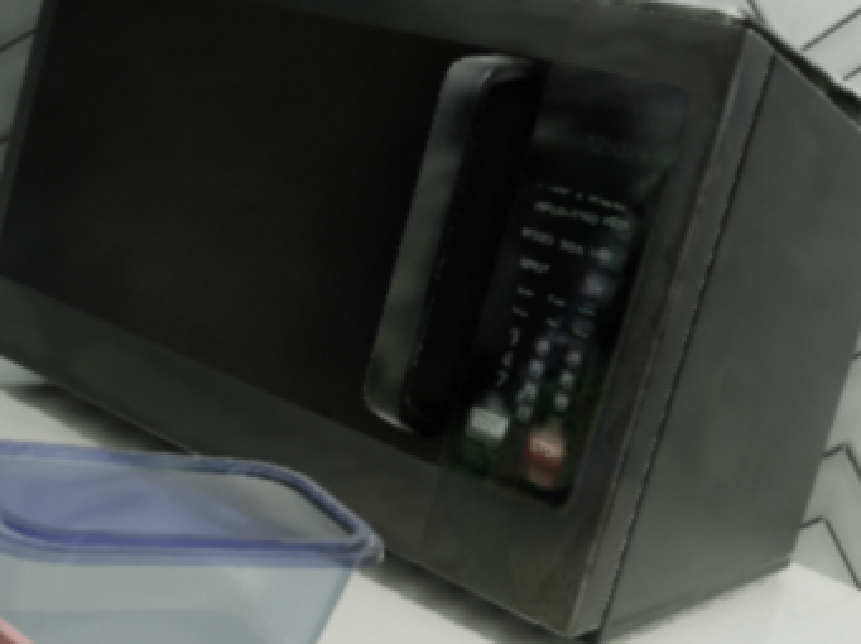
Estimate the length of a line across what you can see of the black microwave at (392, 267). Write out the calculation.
Real size ≈ 60.8 cm
Edges: (0, 170), (845, 381)
Size in the image = √((845 - 0)² + (381 - 170)²) = 871 px
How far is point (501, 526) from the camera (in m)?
0.56
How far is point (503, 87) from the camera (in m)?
0.58
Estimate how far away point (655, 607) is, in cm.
62.4
